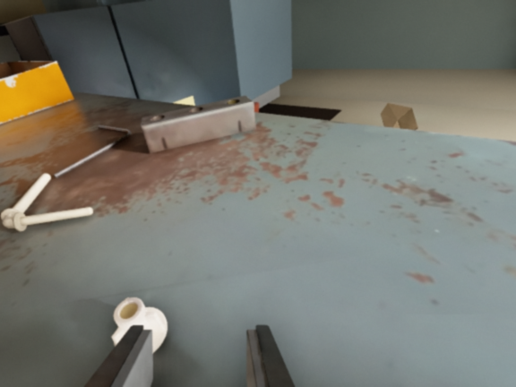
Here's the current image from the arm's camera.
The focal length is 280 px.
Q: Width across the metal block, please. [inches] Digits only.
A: 1.6
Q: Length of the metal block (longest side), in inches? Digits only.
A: 4.7
